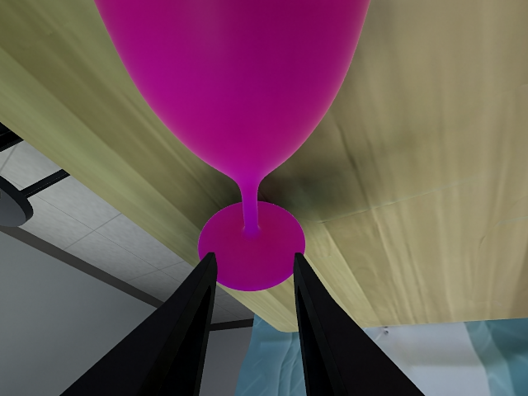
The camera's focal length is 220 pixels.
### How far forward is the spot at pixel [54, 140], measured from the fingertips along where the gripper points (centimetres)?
8.9

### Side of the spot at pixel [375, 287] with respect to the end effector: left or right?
right

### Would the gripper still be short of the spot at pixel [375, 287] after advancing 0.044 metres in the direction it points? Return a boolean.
true

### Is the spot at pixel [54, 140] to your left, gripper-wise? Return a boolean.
true

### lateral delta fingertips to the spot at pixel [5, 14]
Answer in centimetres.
left: 13.2

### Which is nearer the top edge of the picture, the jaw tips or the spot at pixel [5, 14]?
the spot at pixel [5, 14]

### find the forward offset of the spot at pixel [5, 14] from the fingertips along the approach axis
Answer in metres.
0.078

